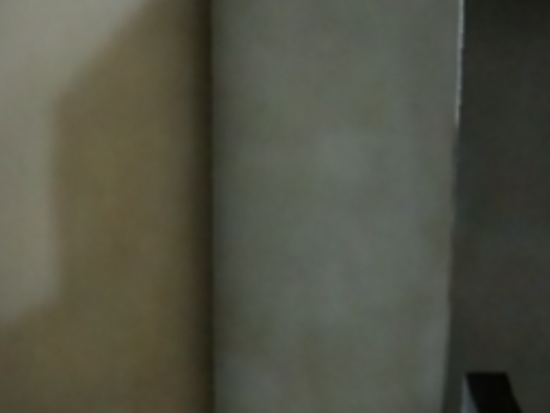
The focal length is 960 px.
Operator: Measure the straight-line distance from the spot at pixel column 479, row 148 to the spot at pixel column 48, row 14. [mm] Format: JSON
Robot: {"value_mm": 113}
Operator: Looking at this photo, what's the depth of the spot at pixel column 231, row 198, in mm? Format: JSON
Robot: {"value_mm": 172}
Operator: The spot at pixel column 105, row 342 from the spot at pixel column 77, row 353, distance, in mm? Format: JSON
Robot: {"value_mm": 6}
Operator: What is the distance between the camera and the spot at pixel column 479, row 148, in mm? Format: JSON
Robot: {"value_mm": 223}
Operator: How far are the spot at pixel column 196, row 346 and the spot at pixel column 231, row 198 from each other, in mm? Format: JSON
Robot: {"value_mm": 30}
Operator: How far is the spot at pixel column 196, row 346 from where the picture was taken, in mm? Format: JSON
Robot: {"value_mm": 181}
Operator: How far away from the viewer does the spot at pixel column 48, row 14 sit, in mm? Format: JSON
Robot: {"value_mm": 146}
